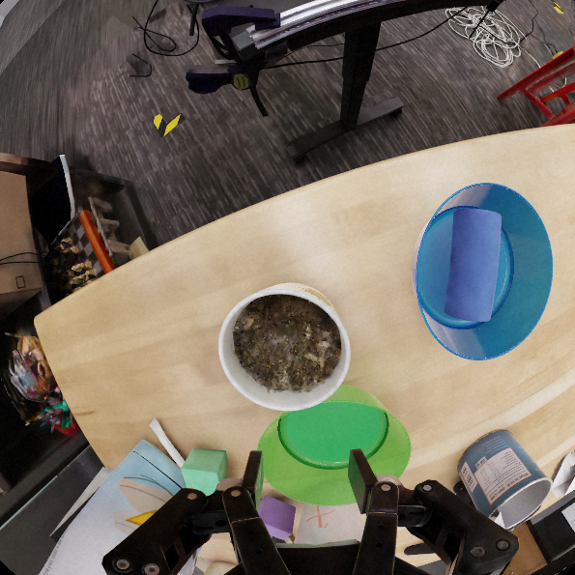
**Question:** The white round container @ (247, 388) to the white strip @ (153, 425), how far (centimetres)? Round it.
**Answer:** approx. 16 cm

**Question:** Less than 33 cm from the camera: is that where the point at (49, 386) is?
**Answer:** no

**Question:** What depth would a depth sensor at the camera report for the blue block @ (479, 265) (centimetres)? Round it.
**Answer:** approx. 15 cm

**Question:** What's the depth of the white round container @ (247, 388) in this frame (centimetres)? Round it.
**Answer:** approx. 17 cm

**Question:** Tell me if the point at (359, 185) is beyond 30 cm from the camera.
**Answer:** no

